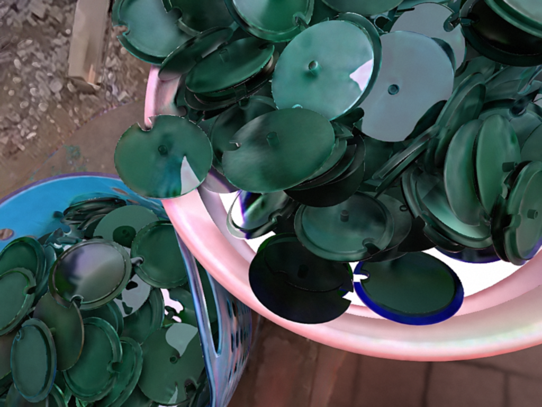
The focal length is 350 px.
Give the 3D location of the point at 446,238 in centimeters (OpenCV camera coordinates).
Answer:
(12.2, 2.4, 24.4)

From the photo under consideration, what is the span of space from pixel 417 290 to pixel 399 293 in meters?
0.014

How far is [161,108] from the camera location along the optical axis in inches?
12.32

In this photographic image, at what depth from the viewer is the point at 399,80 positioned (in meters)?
0.252

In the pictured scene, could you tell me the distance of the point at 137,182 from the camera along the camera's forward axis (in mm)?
272

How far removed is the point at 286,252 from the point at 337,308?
0.059m

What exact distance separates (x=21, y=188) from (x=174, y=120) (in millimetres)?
268

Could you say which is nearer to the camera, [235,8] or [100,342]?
[235,8]

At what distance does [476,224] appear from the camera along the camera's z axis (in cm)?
25.6

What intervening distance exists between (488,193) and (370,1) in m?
0.160

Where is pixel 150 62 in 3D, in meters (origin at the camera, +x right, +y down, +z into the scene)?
(-0.108, -0.126, 0.311)

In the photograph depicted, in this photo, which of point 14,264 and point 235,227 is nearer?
point 235,227

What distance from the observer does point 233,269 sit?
0.266 meters

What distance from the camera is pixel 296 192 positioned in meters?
0.279

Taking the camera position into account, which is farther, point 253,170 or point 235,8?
point 235,8

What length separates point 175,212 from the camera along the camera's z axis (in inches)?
10.79

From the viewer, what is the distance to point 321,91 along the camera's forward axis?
243 mm

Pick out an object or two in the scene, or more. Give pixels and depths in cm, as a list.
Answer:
- green disc (165, 166): 27.9 cm
